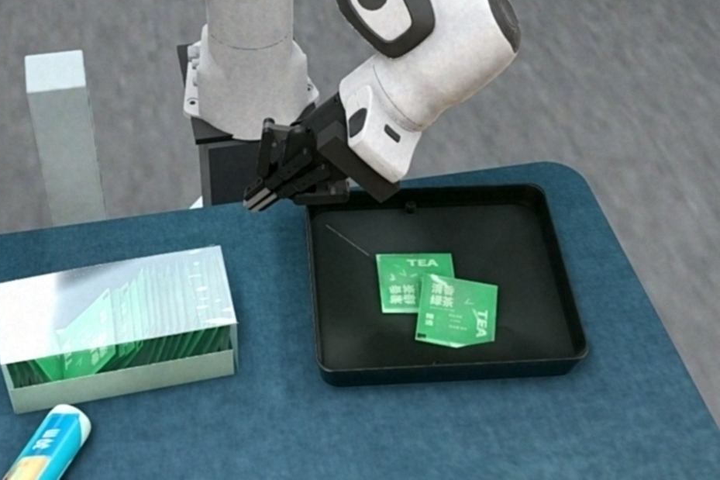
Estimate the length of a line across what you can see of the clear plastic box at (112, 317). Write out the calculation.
True size ≈ 14.3 cm
Edge pixels: (103, 264), (127, 394)
Apparent size = √((127 − 103)² + (394 − 264)²) = 132 px
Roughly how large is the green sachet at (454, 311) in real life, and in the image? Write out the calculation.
True size ≈ 8.8 cm
Edge pixels: (419, 307), (495, 317)
Apparent size = √((495 − 419)² + (317 − 307)²) = 77 px
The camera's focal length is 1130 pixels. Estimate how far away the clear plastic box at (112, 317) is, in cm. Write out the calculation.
Distance = focal length × true size ÷ apparent size = 1130 × 14.3 ÷ 132 = 122.4 cm
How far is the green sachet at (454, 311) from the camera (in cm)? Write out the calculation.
Distance = focal length × true size ÷ apparent size = 1130 × 8.8 ÷ 77 = 129.1 cm
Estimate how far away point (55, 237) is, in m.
1.377
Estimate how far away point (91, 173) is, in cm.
164.9
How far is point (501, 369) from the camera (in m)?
1.229
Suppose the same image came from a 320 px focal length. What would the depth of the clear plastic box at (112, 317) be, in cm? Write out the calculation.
Distance = focal length × true size ÷ apparent size = 320 × 14.3 ÷ 132 = 34.7 cm
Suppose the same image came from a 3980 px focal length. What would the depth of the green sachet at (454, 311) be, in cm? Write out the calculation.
Distance = focal length × true size ÷ apparent size = 3980 × 8.8 ÷ 77 = 454.9 cm
